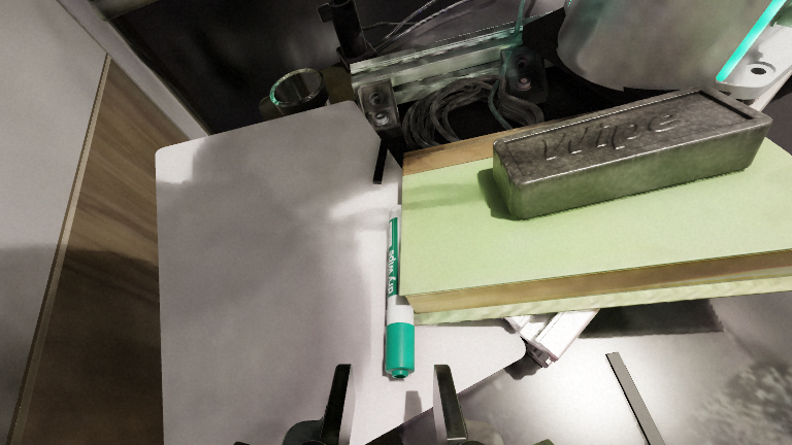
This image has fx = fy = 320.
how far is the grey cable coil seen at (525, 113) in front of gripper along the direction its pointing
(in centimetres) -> Looks like 21.9 cm.
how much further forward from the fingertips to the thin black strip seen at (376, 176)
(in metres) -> I'd say 0.159 m.
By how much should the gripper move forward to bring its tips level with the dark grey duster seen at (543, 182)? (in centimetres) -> 5.4 cm forward.
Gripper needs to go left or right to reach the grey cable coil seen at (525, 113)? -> Right, judging by the image.
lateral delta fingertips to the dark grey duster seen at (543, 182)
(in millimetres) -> Around 80 mm to the right.
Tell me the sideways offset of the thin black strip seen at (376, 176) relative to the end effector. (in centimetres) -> Maybe 1.5 cm to the left.
